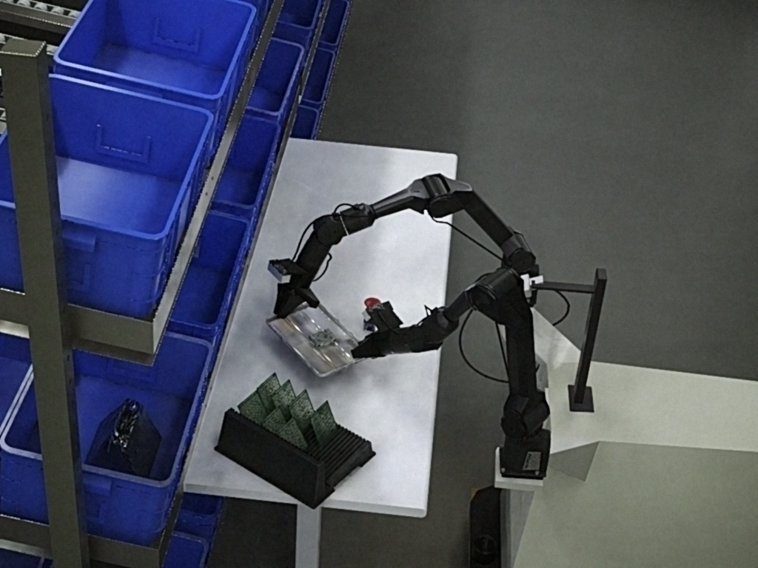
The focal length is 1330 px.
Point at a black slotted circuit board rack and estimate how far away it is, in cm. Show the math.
Pixel: (314, 472)
Opposite edges: (229, 408), (345, 477)
Apparent size = sqrt((345 - 229)^2 + (477 - 408)^2) = 135 px
True size: about 27.6 cm
Distance from the camera = focal length * true size / apparent size = 1330 * 27.6 / 135 = 271.9 cm
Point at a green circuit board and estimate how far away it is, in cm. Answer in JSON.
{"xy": [322, 430], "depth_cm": 274.1}
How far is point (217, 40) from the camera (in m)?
2.860
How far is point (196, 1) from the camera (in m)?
2.809
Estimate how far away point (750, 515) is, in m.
3.017
